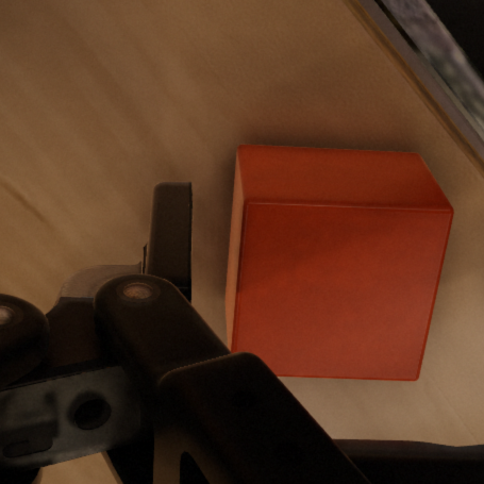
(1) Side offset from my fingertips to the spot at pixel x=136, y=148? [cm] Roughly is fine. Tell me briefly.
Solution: Approximately 4 cm left.
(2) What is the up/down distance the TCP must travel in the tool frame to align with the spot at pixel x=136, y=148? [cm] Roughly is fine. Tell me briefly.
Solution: About 1 cm up.
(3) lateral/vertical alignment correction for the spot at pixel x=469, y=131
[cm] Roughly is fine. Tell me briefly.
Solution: Just 3 cm right and 1 cm up.
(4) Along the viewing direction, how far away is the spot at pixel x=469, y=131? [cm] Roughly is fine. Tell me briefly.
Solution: Roughly 19 cm.
